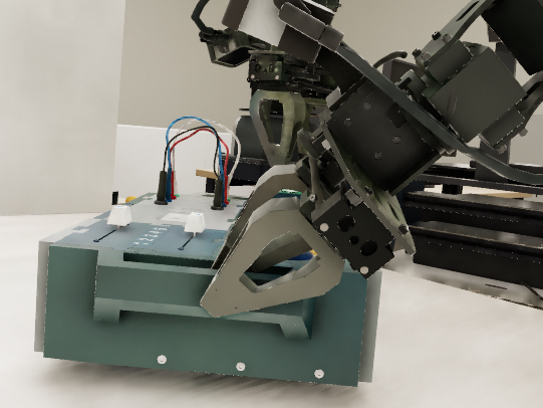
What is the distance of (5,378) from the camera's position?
1.269 ft

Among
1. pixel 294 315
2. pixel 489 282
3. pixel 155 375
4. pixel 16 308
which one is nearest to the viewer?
pixel 294 315

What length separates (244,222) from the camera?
348 mm

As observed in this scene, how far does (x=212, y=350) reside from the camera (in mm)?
381

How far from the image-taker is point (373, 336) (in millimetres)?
389

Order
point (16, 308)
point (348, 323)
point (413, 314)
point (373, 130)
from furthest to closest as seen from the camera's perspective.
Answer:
point (413, 314) → point (16, 308) → point (348, 323) → point (373, 130)

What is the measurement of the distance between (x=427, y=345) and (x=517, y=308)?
204mm

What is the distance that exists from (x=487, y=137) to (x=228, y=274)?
0.14m

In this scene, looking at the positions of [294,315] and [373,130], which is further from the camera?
[294,315]

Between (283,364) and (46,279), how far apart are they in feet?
0.53

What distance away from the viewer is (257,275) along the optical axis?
34.5cm

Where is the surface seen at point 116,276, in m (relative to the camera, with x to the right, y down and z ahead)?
(-0.087, 0.041, 0.339)

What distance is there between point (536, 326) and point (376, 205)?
17.11 inches

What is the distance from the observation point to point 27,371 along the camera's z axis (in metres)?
0.40

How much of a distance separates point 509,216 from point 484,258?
17.8cm

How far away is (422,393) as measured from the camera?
1.366 ft

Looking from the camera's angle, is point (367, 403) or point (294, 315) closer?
point (294, 315)

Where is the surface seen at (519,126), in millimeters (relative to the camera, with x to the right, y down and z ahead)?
(115, -36, 274)

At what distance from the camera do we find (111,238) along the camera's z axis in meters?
0.41

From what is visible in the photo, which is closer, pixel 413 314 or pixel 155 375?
pixel 155 375

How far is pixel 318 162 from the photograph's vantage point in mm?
648

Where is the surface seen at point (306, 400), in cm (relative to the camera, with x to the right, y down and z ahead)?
(2.3, 12.8, 39.1)

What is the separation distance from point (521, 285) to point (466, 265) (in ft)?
0.30
